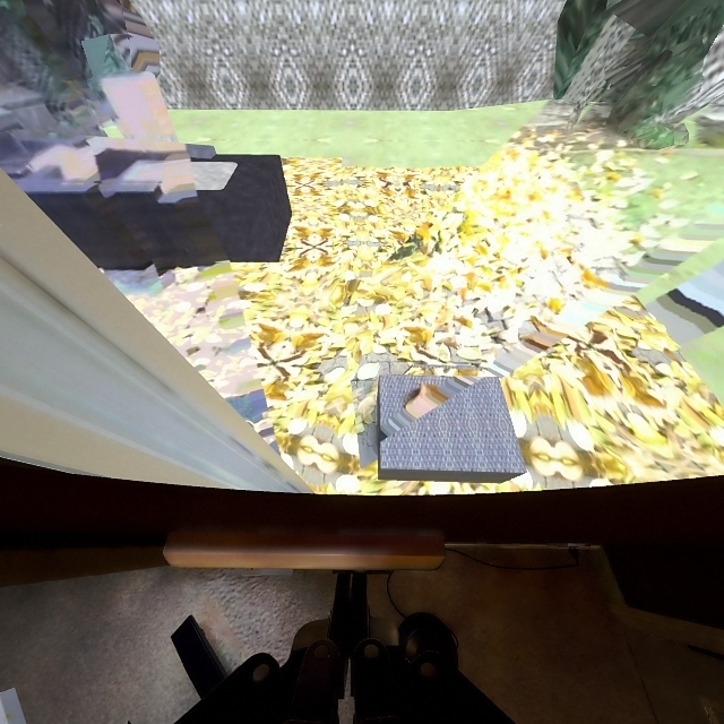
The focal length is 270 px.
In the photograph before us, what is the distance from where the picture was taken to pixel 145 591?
107.1 centimetres

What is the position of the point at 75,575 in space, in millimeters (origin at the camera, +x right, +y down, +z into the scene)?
(-158, 117, 150)

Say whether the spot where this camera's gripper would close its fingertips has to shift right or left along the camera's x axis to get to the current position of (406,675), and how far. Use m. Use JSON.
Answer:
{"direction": "right", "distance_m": 0.020}

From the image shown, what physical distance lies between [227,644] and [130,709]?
0.32 metres

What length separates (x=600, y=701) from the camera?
0.92 m

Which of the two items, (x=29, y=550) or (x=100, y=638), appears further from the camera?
(x=100, y=638)

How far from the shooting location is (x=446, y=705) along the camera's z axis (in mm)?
77

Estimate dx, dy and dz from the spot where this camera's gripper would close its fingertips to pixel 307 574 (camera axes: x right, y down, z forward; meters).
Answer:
(-0.217, 0.743, 0.965)

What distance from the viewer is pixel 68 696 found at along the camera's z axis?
92.0 cm

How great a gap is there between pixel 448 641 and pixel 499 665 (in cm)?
19.2

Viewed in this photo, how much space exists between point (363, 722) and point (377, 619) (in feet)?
0.14

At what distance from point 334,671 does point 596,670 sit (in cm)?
155.3

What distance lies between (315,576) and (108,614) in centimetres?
78.2

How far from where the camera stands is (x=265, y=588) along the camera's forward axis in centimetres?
107.5

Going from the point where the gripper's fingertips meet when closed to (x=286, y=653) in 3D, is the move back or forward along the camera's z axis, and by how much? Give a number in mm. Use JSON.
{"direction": "forward", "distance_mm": 842}

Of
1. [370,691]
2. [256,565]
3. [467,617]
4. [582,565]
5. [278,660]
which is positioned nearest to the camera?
[370,691]

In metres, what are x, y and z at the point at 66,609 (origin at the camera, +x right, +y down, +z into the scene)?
(-1.130, 0.944, 1.041)

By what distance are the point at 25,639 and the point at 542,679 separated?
1856 mm

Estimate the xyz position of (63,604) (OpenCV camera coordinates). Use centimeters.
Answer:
(-114.7, 93.4, 104.8)

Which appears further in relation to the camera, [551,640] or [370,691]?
[551,640]

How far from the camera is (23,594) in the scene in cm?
106.4

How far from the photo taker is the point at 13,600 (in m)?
1.05

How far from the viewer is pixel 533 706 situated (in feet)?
2.98

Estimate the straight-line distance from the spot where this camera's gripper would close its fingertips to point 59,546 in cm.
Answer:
15.3

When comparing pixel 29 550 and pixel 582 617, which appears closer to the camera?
pixel 29 550

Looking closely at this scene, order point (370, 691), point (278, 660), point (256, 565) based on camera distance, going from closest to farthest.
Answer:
point (370, 691)
point (256, 565)
point (278, 660)

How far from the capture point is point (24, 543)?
0.13 meters
